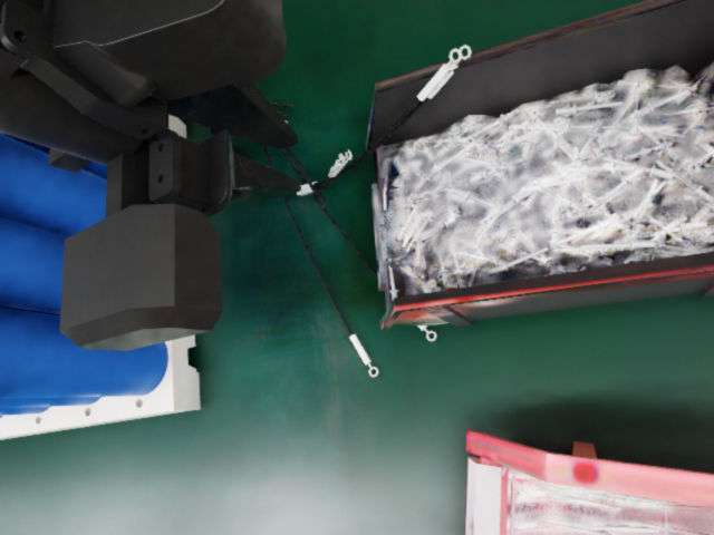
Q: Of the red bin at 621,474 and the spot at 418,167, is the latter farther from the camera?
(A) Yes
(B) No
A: A
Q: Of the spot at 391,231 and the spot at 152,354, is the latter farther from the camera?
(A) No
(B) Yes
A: B
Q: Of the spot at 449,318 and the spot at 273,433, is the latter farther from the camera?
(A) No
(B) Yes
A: B
